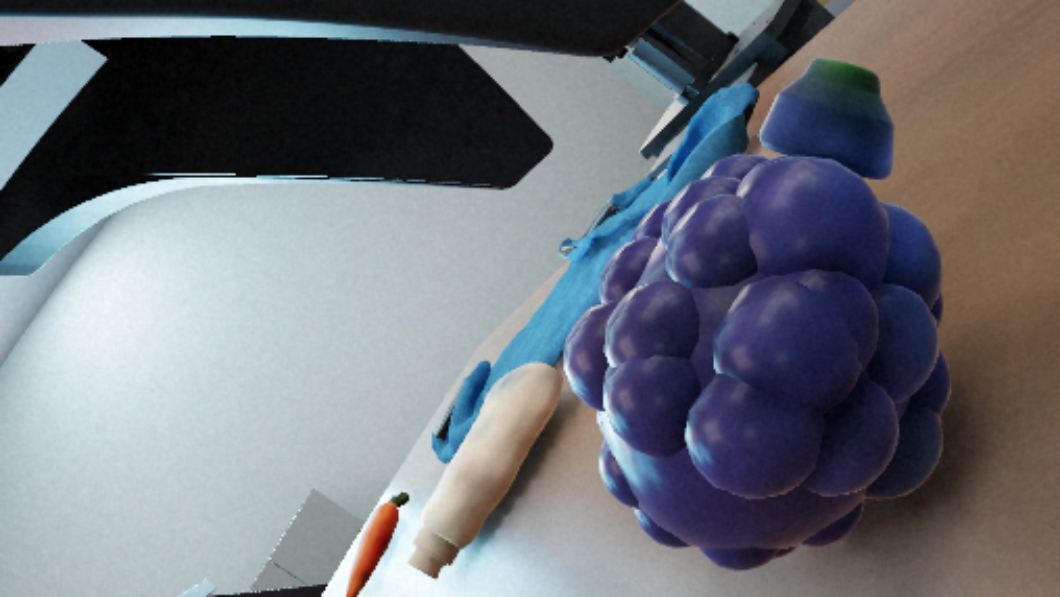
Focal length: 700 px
| width of the purple toy berry at pixel (743, 380) | 4.5 cm |
| the orange toy carrot at pixel (389, 518) or the white bottle at pixel (485, 485) farther away | the orange toy carrot |
| the white bottle at pixel (485, 485) tip-to-tip length | 9.6 cm |
